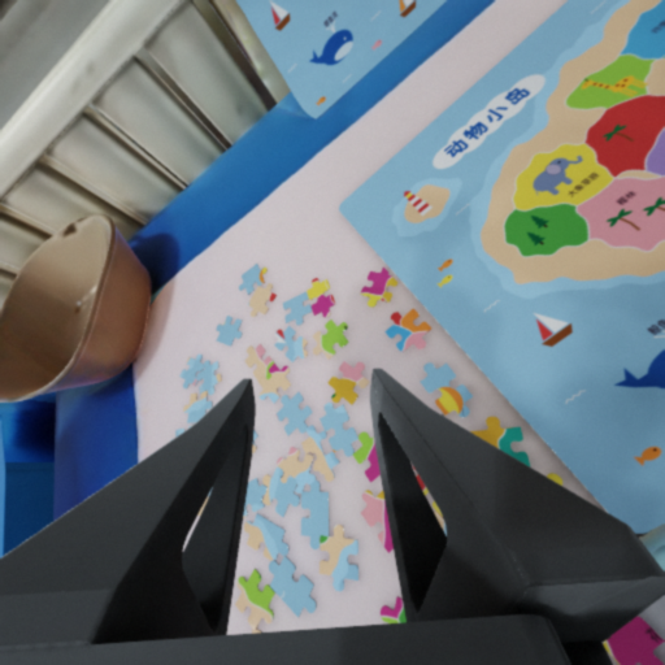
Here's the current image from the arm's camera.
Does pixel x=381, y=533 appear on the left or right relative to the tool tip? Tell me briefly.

My answer: right.

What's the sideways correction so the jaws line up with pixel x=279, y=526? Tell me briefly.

Close to 0.029 meters left.

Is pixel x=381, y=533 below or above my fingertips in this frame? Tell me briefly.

Pixel x=381, y=533 appears below the fingertips in the frame.

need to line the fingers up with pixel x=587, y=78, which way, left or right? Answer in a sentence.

The answer is right.

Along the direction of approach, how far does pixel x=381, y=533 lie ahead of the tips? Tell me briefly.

Pixel x=381, y=533: 0.020 meters.

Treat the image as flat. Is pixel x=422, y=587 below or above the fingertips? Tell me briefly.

In the image, pixel x=422, y=587 is below the fingertips.

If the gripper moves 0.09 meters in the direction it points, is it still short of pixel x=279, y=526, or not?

No.

